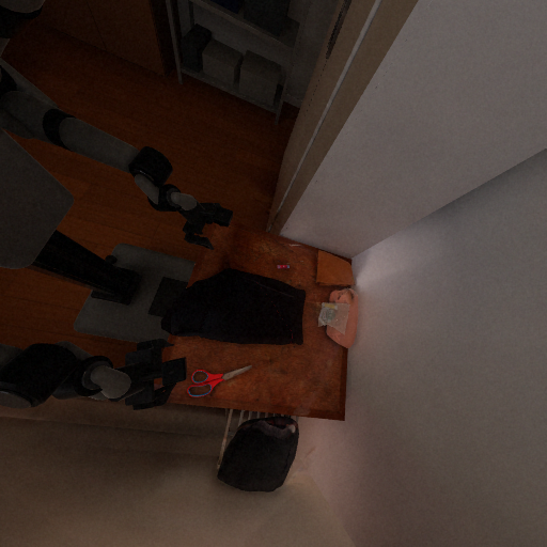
**In this picture, how far from the camera is the dark garment at <225, 296> (mm)? Answer in JSON.**
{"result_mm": 676}

**Looking at this photo, what's the depth of the translucent plastic bag at <338, 313> (mm)? Answer in JSON.**
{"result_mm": 704}

**How far from the dark garment at <225, 296> is the black bag at <246, 453> (mm)? Answer in JSON.**
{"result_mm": 511}

**Which of these two is further from the camera: the surface at <217, 80>, the black bag at <246, 453>? Answer in JSON.**
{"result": "surface at <217, 80>"}

**Distance from the surface at <140, 359> to the translucent plastic bag at <338, 313> (mm)? Answer in JSON.**
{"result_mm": 609}

**Let me know whether the surface at <140, 359> is farther from the camera than 980 mm. Answer in JSON.**
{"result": false}

**Could you check if the surface at <36, 208> is closer to the camera than 520 mm? Answer in JSON.**
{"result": true}

**Checking: how far is the surface at <44, 103> from my camera right now (mm)? Answer in JSON.**
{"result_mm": 341}

